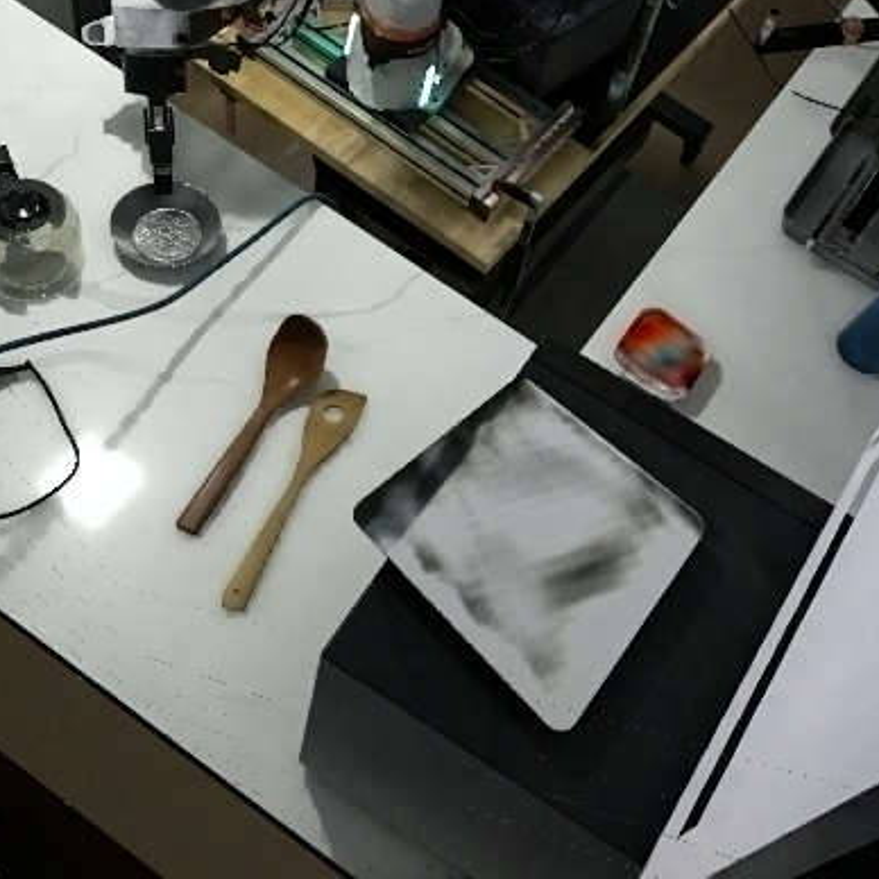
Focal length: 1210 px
Input: Does the shallow round metal dish at (186, 234) measure less than 0.1 m from side to side? Format: JSON
Output: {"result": false}
Input: Does a 0.1 m opening suffice to grasp the tray at (513, 538) across its width? Format: JSON
Output: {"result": false}
Input: Width across the red container at (642, 350), please. I need it in m. Format: JSON
Output: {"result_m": 0.11}
Input: Pick the nearer of the glass coffee pot at (14, 214) and the tray at (513, 538). Format: JSON
Output: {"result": "tray"}
Input: Report the depth value at the light wooden slotted spatula at (329, 440). I need it in m. Format: JSON
Output: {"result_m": 1.40}
